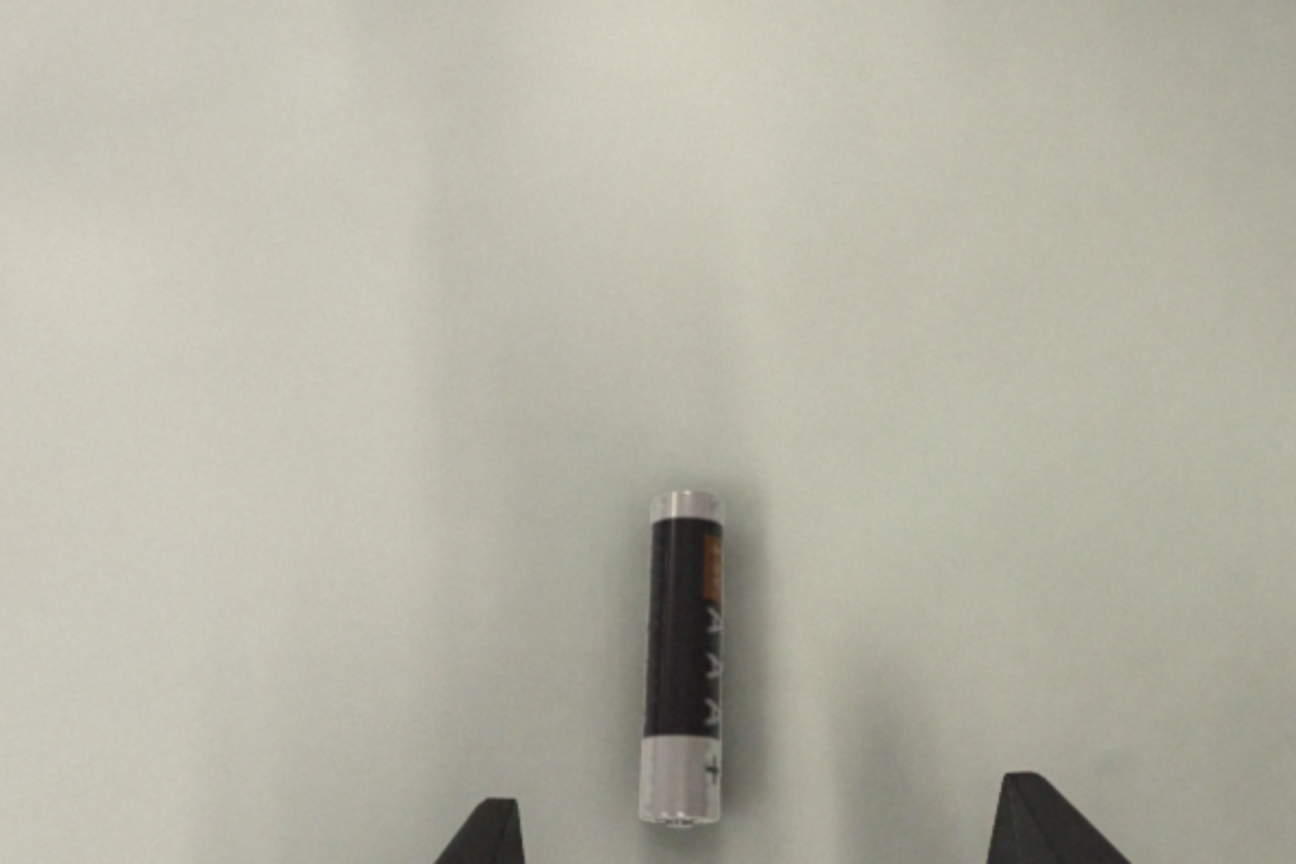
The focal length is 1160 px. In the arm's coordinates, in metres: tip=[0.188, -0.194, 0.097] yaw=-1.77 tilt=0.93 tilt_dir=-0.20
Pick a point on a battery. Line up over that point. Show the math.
Battery: pixel (690, 590)
Where the gripper would land: (739, 856)
Gap right in the image: about -0.007 m
Gap up in the image: about 0.033 m
Image right, in the arm's axes = (cos(yaw), sin(yaw)) = (cos(-1.77), sin(-1.77)) = (-0.198, -0.980)
Image up, in the arm's axes = (-sin(yaw), cos(yaw)) = (0.980, -0.198)
Move = gap right * image right + gap up * image up = -0.007 * (-0.198, -0.980) + 0.033 * (0.980, -0.198) = (0.034, 0.000) m
Goal = tip + move = (0.188, -0.194) + (0.034, 0.000) = (0.222, -0.194) m
Distance to move = sqrt(0.034^2 + 0.000^2) = 0.034 m
Lined up to begin with (within 0.02 m)? 0.034 >= 0.02, so no
